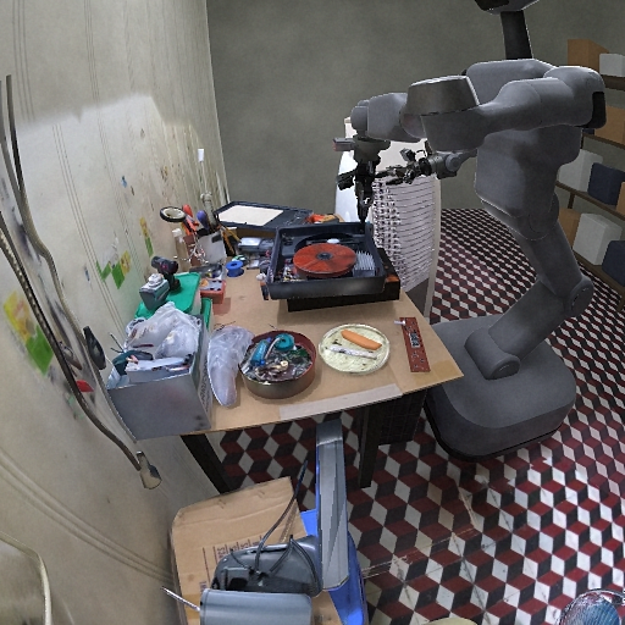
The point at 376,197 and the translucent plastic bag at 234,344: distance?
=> Roughly 878 millimeters.
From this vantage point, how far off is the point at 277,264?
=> Roughly 871 millimeters.
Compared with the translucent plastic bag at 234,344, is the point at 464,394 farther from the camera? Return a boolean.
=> True
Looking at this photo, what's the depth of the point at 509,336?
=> Looks like 973 millimeters.
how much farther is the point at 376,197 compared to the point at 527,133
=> Close to 705 millimeters.
